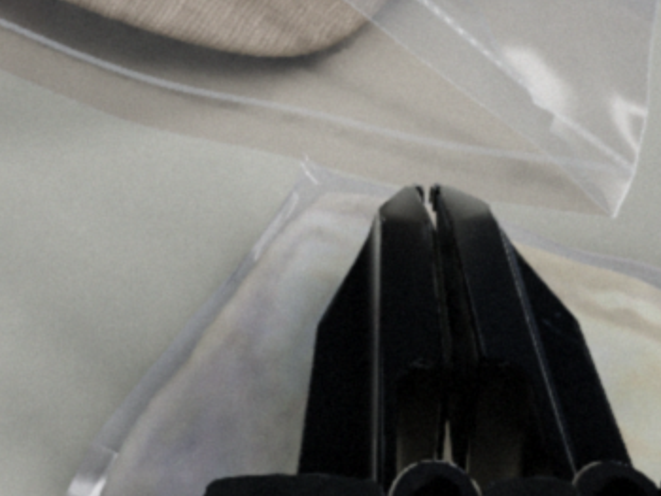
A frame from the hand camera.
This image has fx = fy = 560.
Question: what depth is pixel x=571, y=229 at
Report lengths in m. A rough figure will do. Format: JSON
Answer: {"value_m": 0.13}

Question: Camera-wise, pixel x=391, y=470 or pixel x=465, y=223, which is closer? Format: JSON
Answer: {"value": "pixel x=391, y=470"}

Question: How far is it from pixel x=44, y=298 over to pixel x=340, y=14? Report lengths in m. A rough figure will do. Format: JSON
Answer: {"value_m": 0.10}

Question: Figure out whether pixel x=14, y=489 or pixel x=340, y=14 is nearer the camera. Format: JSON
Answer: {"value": "pixel x=14, y=489"}

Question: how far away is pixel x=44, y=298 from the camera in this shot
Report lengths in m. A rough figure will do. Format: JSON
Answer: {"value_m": 0.13}

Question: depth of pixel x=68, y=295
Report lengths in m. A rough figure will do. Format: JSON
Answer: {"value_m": 0.13}

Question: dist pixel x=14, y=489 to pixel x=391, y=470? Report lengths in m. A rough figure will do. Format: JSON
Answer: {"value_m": 0.10}

